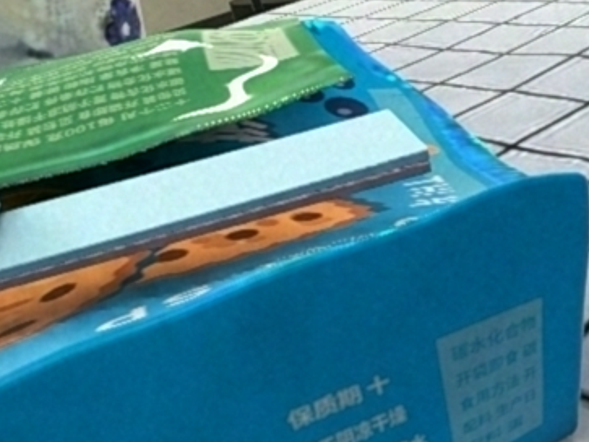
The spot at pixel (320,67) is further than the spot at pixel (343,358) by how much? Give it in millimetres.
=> 46 millimeters.
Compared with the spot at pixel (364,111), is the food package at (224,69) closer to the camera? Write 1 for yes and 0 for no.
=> 1
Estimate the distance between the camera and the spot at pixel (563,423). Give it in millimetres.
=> 108 millimeters.
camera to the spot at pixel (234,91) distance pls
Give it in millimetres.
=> 135 millimeters.
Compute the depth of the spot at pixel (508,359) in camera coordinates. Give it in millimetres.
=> 97 millimeters.
